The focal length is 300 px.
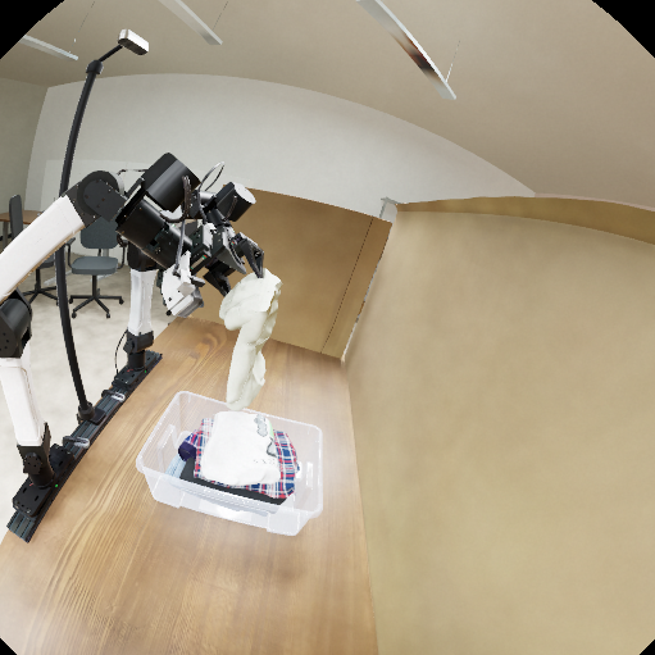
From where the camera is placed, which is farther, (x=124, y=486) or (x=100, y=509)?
(x=124, y=486)

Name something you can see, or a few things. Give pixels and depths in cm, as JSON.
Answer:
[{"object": "folded cream trousers", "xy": [257, 310], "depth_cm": 46.4}, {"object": "folded white cloth", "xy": [250, 435], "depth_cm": 61.8}]

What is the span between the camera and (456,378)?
485mm

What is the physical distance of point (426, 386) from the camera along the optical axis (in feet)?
1.93

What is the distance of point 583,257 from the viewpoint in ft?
0.86

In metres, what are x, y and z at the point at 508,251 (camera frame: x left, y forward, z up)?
(-0.293, 0.421, 0.128)

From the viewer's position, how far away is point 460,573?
0.938 feet

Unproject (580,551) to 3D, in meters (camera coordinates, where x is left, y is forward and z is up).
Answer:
(-0.240, 0.152, -0.204)

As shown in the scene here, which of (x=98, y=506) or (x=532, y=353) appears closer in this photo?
(x=532, y=353)

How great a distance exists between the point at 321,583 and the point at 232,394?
0.45 m

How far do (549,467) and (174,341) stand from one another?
1246mm

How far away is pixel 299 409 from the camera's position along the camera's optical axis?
1.01 meters

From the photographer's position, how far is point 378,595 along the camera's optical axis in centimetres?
43.7

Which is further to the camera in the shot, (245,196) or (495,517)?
(245,196)

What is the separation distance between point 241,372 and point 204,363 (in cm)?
63.6

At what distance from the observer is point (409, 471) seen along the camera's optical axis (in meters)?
0.54

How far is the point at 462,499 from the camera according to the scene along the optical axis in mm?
359

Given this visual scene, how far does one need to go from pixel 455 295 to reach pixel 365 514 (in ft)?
1.86
